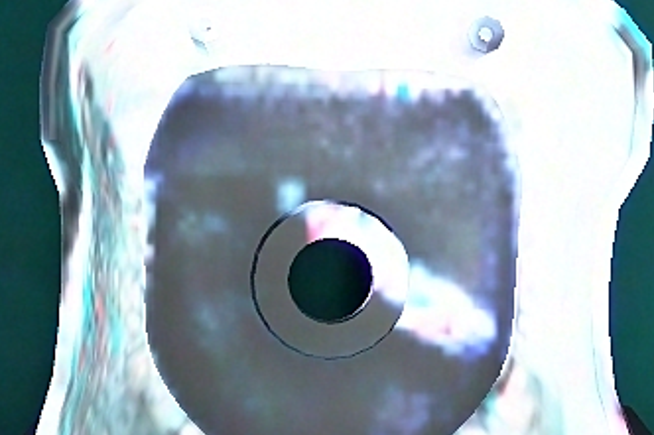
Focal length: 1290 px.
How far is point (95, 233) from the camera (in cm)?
16.0
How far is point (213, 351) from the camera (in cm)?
17.4
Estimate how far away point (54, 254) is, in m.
0.20
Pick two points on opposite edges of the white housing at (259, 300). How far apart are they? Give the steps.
Physical span ≈ 6.5 cm
Edge pixels: (61, 296), (608, 309)
Apparent span = √((608 − 61)² + (309 − 296)²) = 547 px
